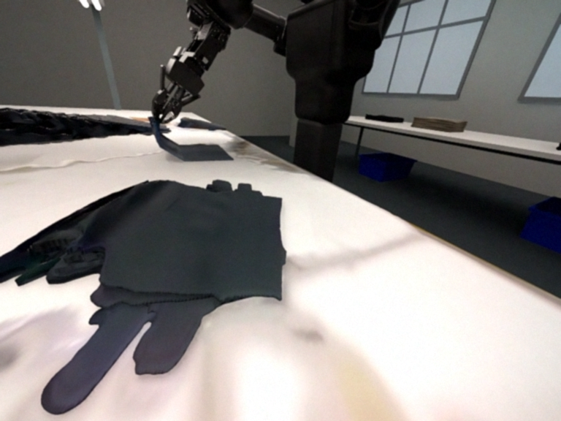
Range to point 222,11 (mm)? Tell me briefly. 521mm, roughly.
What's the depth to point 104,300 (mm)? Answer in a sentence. I'd estimate 205mm.
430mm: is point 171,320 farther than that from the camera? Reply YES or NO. NO
